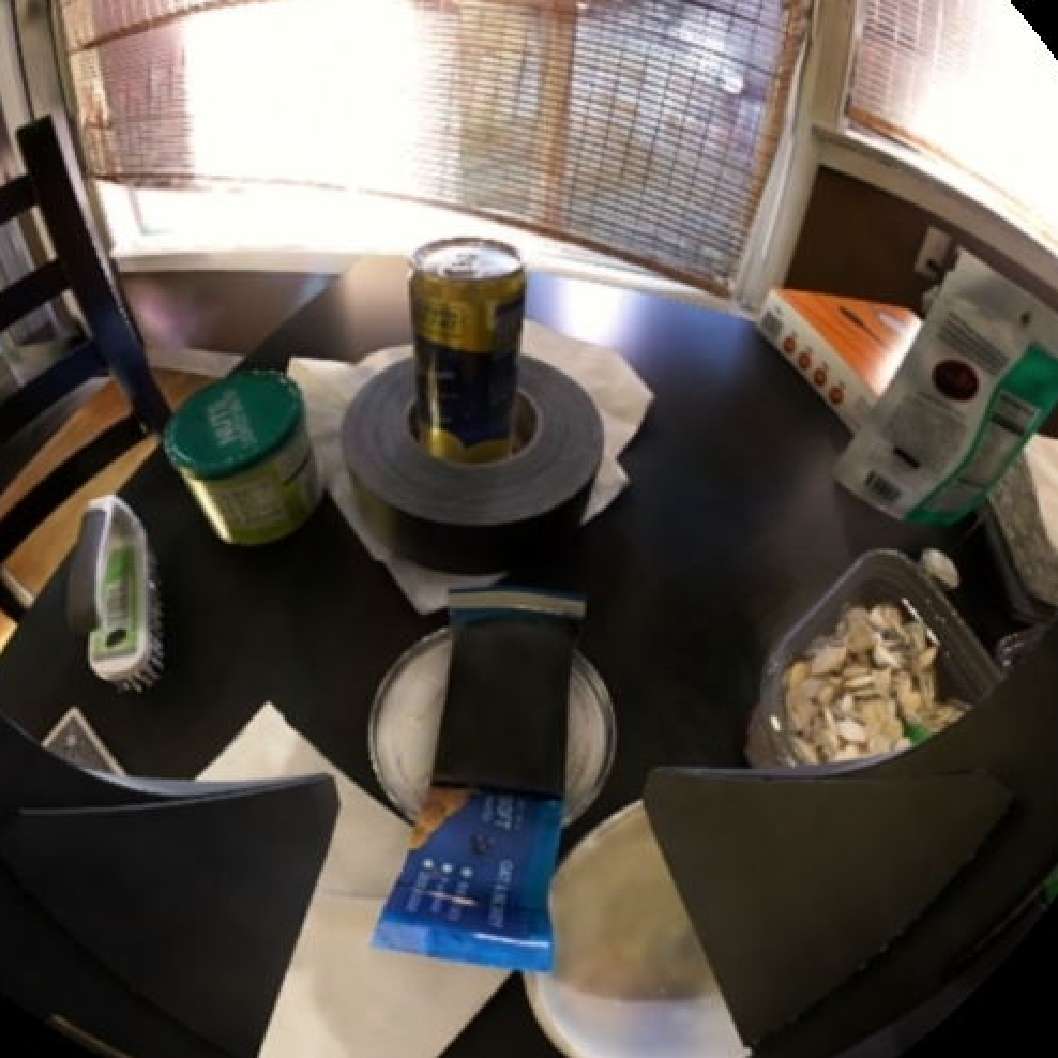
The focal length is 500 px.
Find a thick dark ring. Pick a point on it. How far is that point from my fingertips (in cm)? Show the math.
Where the fingertips would meet: pixel (493, 794), depth: about 9.9 cm
Thick dark ring: pixel (510, 508), depth: about 24.1 cm
Ahead = object depth - fingertip depth = 24.1 - 9.9 = 14.2 cm
Right of the fingertips: about 1.5 cm
Down from the fingertips: about -5.8 cm
Total distance = sqrt(ahead^2 + right^2 + down^2) = sqrt(14.2^2 + 1.5^2 + (-5.8)^2) = 15.4 cm
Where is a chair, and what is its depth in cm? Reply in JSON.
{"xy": [67, 221], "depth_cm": 42.7}
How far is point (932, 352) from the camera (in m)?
0.206
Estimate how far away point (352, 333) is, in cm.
44.6
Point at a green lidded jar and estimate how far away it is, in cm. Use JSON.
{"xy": [266, 502], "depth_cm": 26.0}
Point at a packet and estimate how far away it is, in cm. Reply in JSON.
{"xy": [472, 859], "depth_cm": 11.5}
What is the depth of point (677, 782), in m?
0.082
